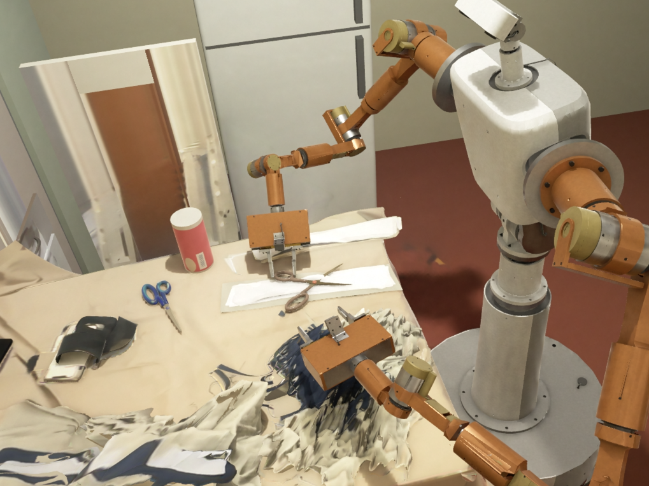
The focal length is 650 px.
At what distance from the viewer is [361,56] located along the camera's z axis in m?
2.31

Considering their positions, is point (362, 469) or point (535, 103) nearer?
point (535, 103)

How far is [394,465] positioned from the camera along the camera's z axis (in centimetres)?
124.6

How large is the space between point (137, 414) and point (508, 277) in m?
0.88

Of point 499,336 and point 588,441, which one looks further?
point 588,441

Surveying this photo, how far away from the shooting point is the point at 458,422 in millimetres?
1001

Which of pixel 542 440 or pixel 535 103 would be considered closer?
pixel 535 103

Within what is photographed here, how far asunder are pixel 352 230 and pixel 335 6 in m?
0.89

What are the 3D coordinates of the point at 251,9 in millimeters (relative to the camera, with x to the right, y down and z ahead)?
(-244, -788, 2185)

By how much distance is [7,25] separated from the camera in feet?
6.58

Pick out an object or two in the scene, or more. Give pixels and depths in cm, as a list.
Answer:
- blue handled scissors (162, 299): 164.7 cm
- red can (192, 246): 167.1 cm

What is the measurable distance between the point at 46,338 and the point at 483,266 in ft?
6.01

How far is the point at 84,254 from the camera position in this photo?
238.9 cm

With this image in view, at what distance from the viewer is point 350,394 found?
132.0 centimetres

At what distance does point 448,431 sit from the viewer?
100.2cm

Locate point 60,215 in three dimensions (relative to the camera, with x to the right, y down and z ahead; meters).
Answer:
(-0.910, -0.095, 2.233)

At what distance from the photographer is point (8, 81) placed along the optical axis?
194.5 centimetres

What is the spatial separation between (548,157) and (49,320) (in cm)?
125.4
